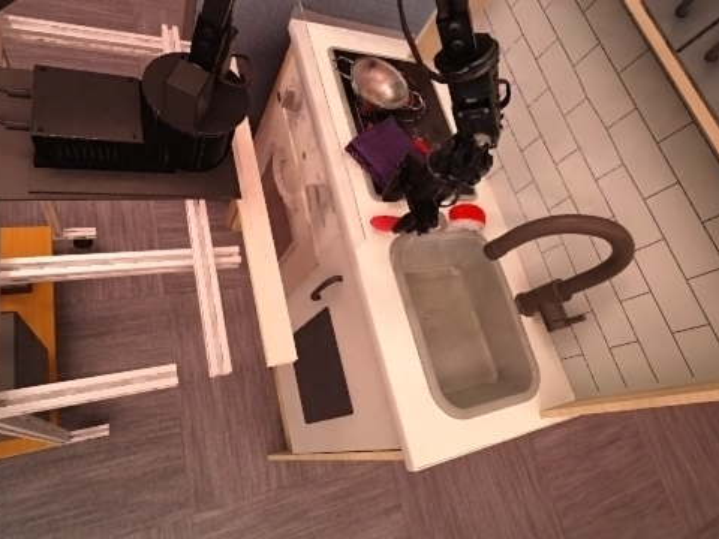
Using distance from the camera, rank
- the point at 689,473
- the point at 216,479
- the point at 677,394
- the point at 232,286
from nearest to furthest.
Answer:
the point at 677,394
the point at 216,479
the point at 232,286
the point at 689,473

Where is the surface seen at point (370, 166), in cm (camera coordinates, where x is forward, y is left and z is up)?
(59.3, -1.4, 14.2)

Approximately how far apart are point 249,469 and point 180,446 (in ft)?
0.542

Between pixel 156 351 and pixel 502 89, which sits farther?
pixel 156 351

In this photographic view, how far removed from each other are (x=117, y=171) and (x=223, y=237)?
0.736 metres

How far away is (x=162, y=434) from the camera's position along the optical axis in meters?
0.912

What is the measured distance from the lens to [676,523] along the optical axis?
4.890ft

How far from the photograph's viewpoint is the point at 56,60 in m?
1.133

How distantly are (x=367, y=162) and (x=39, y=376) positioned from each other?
26.29 inches

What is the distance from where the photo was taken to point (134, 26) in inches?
50.92

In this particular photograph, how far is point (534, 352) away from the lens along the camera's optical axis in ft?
2.000

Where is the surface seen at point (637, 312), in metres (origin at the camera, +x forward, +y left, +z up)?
(0.535, -0.327, -0.051)

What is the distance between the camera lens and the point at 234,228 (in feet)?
3.804

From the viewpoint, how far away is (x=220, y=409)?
987 mm

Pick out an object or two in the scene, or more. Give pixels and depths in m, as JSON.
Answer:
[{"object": "silver metal wok", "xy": [382, 78], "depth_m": 0.674}]

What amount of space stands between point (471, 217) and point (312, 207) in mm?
227

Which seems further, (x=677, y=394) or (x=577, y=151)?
(x=577, y=151)

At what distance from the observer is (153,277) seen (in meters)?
1.031
